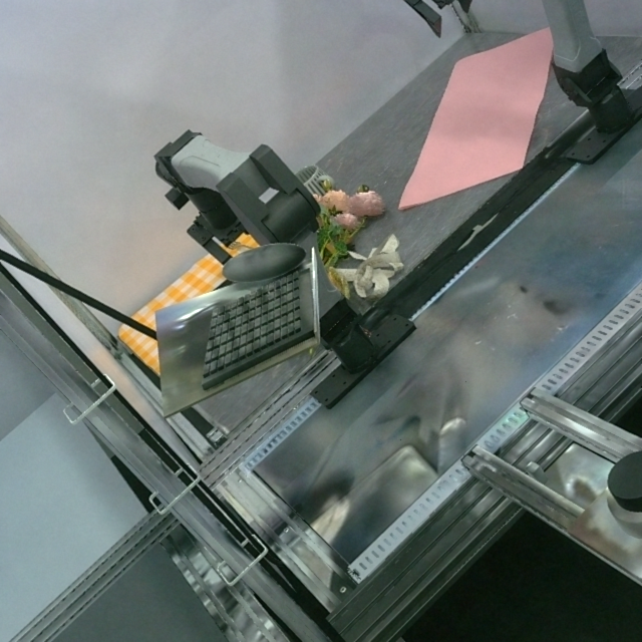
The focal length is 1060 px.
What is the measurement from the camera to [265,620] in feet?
4.604

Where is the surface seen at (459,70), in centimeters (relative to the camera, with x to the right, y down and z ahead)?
(31.3, -56.4, 238.7)

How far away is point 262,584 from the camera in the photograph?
1528mm

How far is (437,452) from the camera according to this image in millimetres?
1454

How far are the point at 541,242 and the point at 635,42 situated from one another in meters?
0.594

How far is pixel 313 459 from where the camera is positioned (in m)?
1.610

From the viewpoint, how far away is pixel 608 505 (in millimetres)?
1115

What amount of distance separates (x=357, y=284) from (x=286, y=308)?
72.4cm

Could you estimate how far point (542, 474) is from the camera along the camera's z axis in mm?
1291

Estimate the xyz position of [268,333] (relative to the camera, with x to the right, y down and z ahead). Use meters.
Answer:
(-0.057, 0.014, 1.146)

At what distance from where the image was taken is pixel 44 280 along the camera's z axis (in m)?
1.165

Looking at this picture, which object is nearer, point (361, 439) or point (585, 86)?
point (361, 439)

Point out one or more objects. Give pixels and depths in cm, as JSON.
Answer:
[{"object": "white ribbon", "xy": [362, 274], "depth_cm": 193.0}, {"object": "pink paper", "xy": [491, 120], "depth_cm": 214.1}, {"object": "keyboard", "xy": [232, 354], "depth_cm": 112.3}]

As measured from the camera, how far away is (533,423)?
1.400 m

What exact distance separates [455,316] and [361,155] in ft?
2.672

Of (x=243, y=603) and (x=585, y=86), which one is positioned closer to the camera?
(x=243, y=603)

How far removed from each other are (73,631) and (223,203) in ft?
2.328

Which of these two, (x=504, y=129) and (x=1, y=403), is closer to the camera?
(x=504, y=129)
